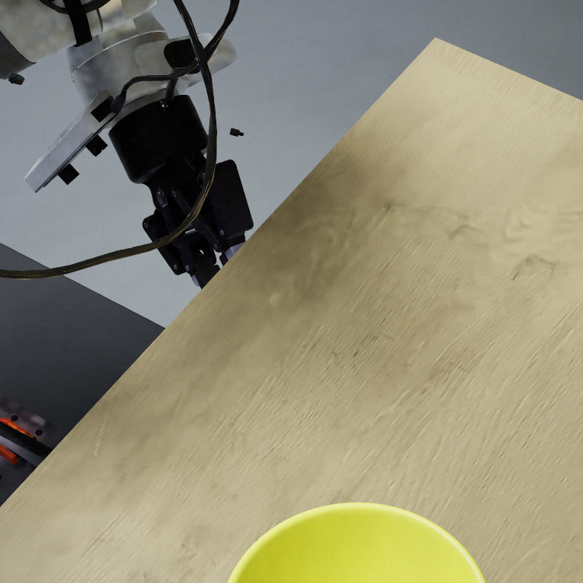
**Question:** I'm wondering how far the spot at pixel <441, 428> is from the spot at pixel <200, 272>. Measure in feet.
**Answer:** It's about 1.0 feet.

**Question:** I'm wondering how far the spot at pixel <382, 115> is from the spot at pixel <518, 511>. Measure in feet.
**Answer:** It's about 1.3 feet.

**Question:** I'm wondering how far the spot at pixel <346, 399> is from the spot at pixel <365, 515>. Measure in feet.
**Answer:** It's about 0.5 feet.

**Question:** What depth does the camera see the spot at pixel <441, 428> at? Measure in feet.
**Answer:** It's about 4.4 feet away.

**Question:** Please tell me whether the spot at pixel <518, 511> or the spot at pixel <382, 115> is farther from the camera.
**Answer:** That would be the spot at pixel <382, 115>.

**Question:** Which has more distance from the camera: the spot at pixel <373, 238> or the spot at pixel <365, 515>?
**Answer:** That would be the spot at pixel <373, 238>.

